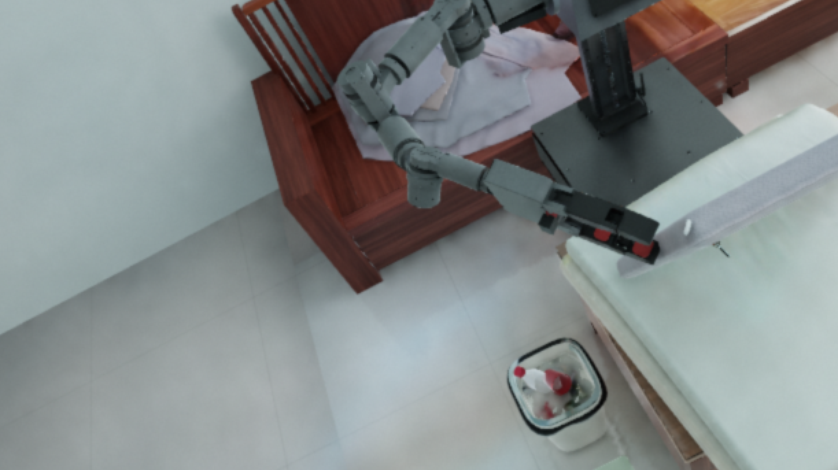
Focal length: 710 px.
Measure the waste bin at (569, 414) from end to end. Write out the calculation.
Actual size ≈ 33.8 cm
Opposite edges: (537, 348), (585, 445)
Size in pixels = sqrt((585 - 537)^2 + (445 - 348)^2) = 108 px
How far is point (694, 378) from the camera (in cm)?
152.1
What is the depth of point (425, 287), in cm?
272.4
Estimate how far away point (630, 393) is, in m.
2.210
